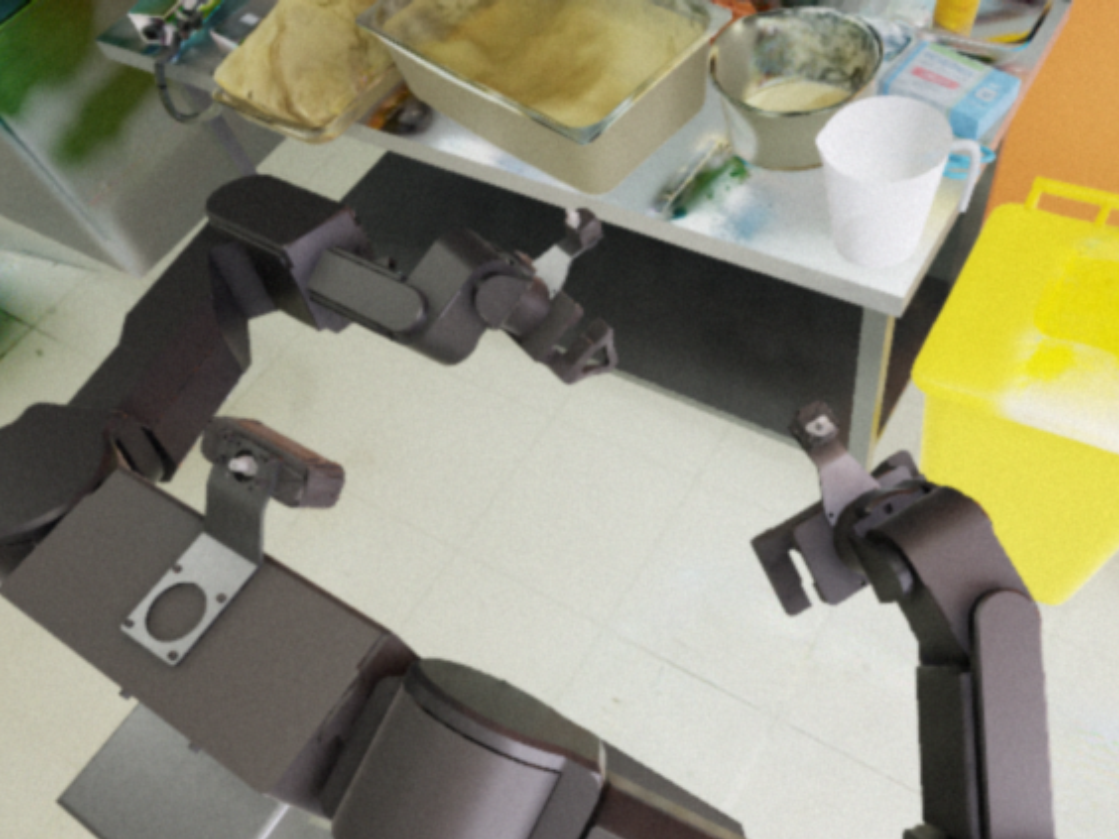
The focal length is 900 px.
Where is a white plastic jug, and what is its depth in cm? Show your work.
Position in the image: (885, 203)
Edges: (889, 95), (916, 249)
Span in the image = √((916 − 889)² + (249 − 95)²) = 156 px
Physical span ≈ 19.2 cm
Depth = focal length × physical span / span in the image = 900 × 19.2 / 156 = 110.8 cm
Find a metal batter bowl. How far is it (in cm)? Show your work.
Position in the image: (782, 80)
Edges: (792, 8), (804, 170)
Span in the image = √((804 − 792)² + (170 − 8)²) = 162 px
Physical span ≈ 24.3 cm
Depth = focal length × physical span / span in the image = 900 × 24.3 / 162 = 135.0 cm
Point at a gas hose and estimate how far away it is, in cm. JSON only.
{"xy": [163, 60], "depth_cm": 167.1}
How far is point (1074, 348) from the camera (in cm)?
128.1
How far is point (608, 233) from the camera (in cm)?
217.8
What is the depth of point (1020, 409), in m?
1.28
